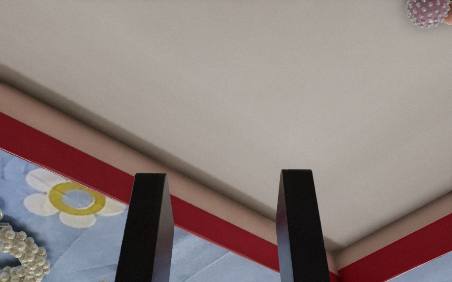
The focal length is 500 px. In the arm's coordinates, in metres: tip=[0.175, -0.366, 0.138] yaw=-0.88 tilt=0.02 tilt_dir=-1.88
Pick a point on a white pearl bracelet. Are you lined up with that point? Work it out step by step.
White pearl bracelet: pixel (32, 272)
Going straight down, the gripper lands at: (222, 34)
Gap right in the image ≈ -0.099 m
Gap up in the image ≈ -0.137 m
Image right, in the arm's axes = (cos(yaw), sin(yaw)) = (cos(-0.88), sin(-0.88)) = (0.637, -0.771)
Image up, in the arm's axes = (-sin(yaw), cos(yaw)) = (0.771, 0.637)
Move = gap right × image right + gap up × image up = -0.099 × (0.637, -0.771) + (-0.137) × (0.771, 0.637) = (-0.169, -0.011) m
Target = tip + move = (0.175, -0.366) + (-0.169, -0.011) = (0.006, -0.377) m
Distance to move = √((-0.169)² + (-0.011)²) = 0.169 m
Lined up (within 0.02 m)? 0.169 ≥ 0.02, so no
